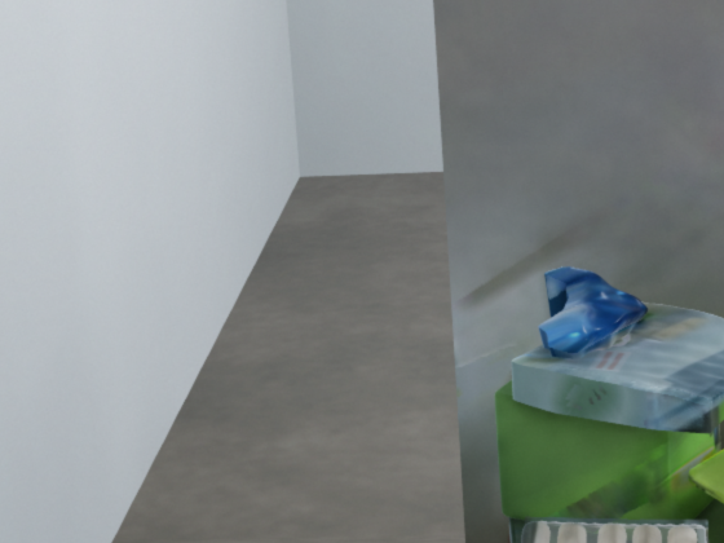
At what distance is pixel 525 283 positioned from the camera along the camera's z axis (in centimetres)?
183.6

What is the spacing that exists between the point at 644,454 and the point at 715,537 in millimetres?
101

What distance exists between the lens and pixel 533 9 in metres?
1.756

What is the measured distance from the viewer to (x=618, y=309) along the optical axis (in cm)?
165.9

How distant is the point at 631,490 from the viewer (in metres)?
1.625

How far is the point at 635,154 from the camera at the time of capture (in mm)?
1790

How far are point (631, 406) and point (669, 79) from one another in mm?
345

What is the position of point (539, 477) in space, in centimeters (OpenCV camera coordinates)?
(14.9, 17.3, 167.0)

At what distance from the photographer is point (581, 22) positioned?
1755mm

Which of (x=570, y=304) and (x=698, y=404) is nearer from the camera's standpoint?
(x=698, y=404)

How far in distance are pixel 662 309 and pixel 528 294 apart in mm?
159

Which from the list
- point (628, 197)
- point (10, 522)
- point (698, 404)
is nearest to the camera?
point (698, 404)

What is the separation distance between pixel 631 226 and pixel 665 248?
0.123 ft

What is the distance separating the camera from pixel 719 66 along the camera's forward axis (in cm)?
175.4

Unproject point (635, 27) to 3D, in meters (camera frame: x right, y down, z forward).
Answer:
(0.241, -0.215, 1.751)

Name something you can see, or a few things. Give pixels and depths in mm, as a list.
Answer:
- blue packet (573, 313): 1642 mm

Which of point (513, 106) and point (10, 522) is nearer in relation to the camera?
point (513, 106)

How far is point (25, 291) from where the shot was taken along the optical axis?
2.755 m
